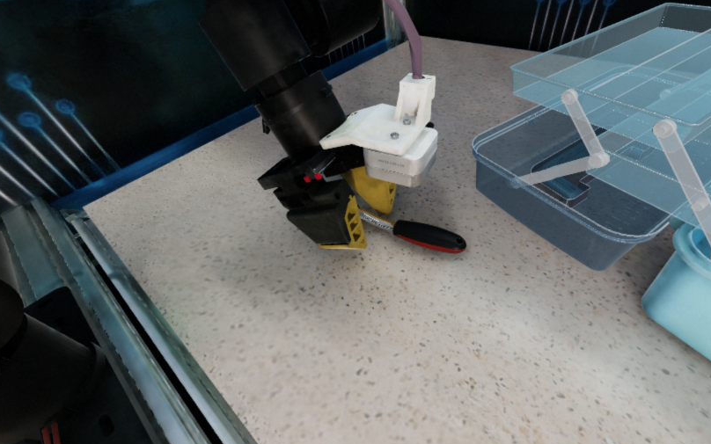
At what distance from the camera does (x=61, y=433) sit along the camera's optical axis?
22.3cm

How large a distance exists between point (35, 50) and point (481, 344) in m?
0.555

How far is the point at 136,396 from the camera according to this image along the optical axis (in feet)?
0.832

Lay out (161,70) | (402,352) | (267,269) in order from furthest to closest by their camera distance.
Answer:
(161,70)
(267,269)
(402,352)

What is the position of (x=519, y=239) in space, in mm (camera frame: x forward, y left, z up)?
(275, -151, -16)

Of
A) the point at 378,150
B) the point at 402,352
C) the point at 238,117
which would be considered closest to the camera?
the point at 378,150

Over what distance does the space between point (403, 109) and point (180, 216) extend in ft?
0.950

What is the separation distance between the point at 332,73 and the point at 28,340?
64.0cm

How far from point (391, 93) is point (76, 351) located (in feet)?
1.581

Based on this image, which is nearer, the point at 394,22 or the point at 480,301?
the point at 480,301

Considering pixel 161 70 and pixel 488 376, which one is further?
pixel 161 70

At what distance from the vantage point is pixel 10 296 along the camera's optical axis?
0.574 ft

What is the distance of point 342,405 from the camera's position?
213 mm

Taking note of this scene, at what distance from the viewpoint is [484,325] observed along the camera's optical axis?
0.229 meters

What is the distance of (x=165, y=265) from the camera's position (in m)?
0.330

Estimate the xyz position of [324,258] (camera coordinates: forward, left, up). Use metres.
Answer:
(0.301, 0.027, -0.033)

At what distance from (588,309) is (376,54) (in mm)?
730

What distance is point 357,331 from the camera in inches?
9.67

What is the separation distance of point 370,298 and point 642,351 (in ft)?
0.633

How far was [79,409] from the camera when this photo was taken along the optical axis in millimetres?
228

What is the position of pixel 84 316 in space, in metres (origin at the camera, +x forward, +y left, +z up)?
(0.284, 0.214, -0.075)

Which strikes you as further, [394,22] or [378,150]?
[394,22]

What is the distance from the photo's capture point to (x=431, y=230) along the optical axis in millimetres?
279
